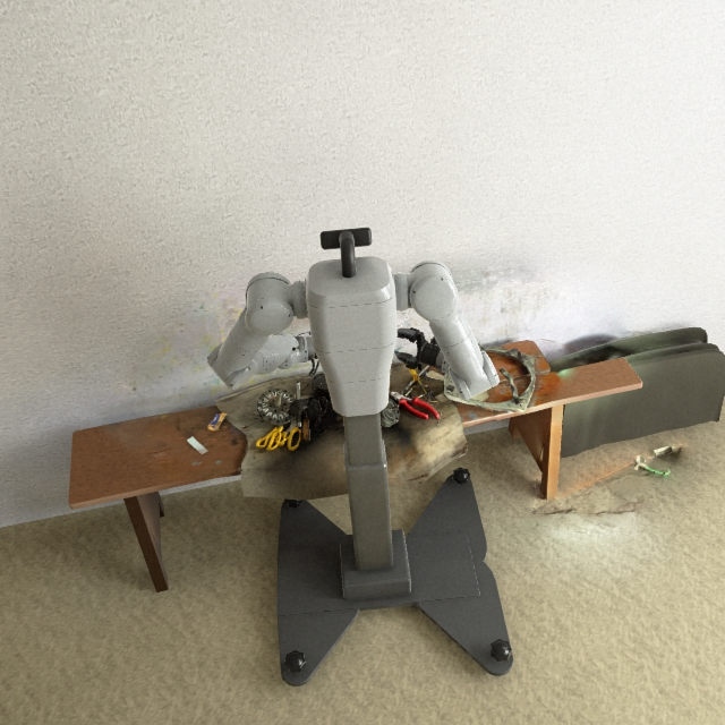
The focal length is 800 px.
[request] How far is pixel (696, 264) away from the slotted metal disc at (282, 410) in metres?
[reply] About 1.58 m, straight-line.
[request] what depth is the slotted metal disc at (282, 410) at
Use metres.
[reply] Depth: 2.64 m.
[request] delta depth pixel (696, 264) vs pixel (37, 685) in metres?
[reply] Roughly 0.39 m farther from the camera.
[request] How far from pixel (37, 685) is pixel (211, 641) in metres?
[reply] Roughly 0.55 m.
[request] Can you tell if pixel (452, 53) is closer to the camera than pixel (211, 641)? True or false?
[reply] True.
